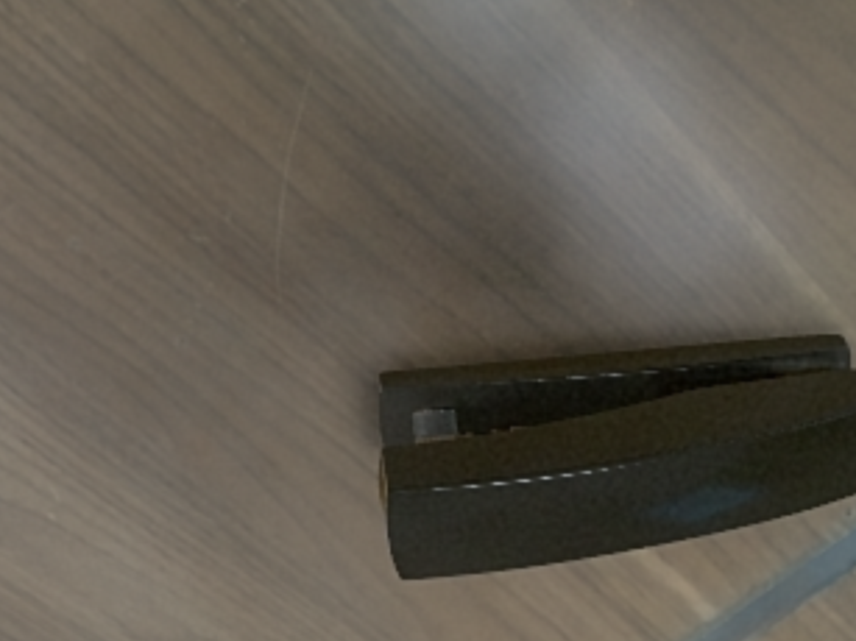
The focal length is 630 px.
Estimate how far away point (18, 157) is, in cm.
19.4
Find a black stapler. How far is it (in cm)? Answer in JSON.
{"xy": [717, 447], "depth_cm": 16.6}
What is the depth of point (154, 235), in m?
0.201
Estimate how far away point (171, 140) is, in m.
0.192
